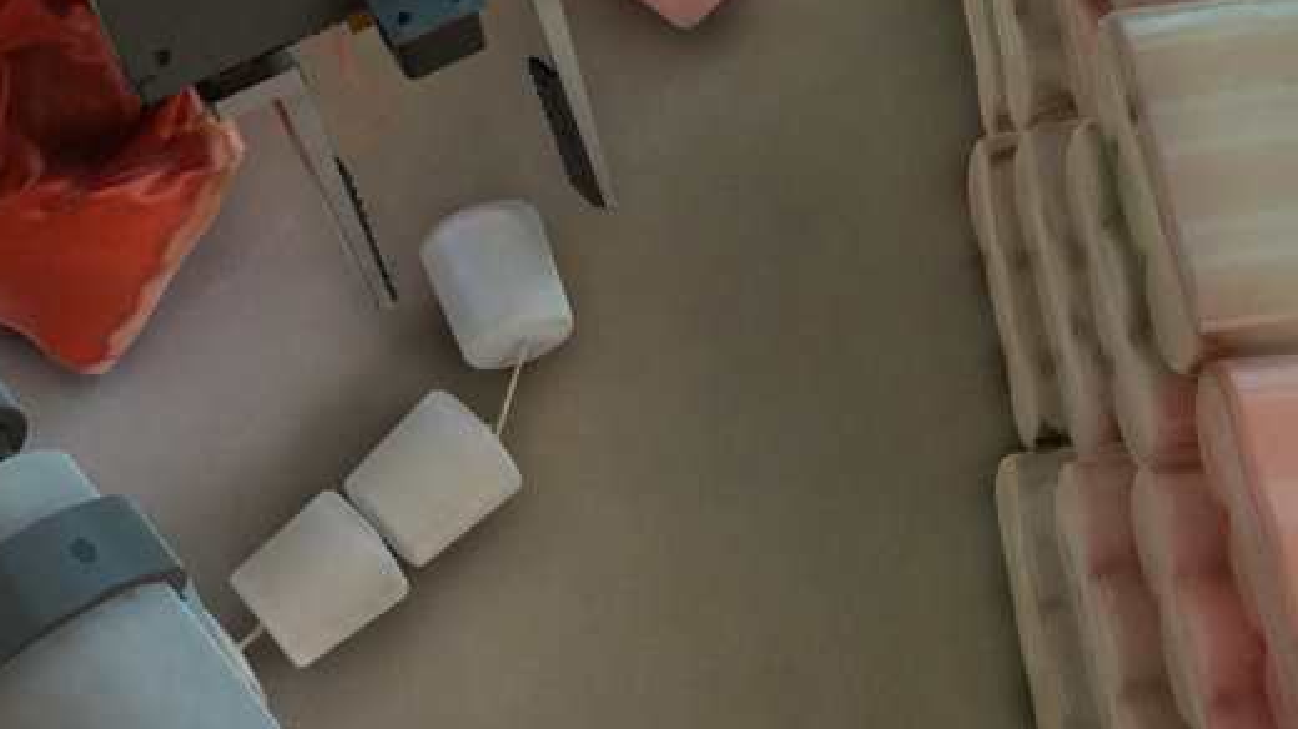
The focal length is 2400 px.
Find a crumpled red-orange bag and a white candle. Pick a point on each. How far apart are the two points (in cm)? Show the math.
Crumpled red-orange bag: at (41, 228), depth ≈ 69.9 cm
White candle: at (507, 265), depth ≈ 70.2 cm
Offset in the image plane ≈ 13.6 cm
Depth offset = 70.2 - 69.9 = 0.3 cm
Total distance = √(offset in the image plane² + depth offset²) = √(13.6² + 0.3²) = 13.6 cm
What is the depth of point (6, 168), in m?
0.726
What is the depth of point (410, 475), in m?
0.676
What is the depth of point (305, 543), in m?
0.668
